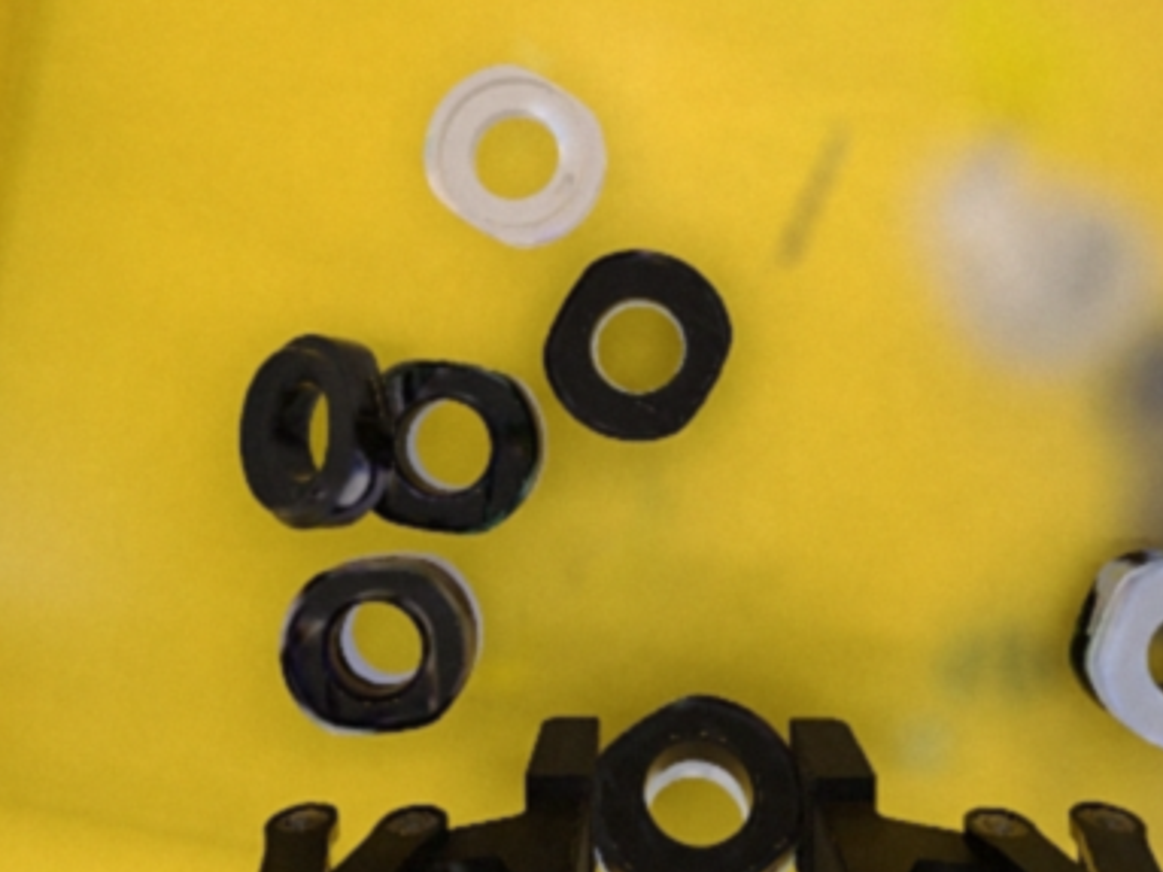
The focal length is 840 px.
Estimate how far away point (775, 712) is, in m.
0.130
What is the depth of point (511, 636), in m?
0.130
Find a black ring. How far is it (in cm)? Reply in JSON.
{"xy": [344, 366], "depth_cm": 11.2}
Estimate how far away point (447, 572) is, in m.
0.125
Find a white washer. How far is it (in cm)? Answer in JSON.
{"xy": [457, 138], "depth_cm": 12.5}
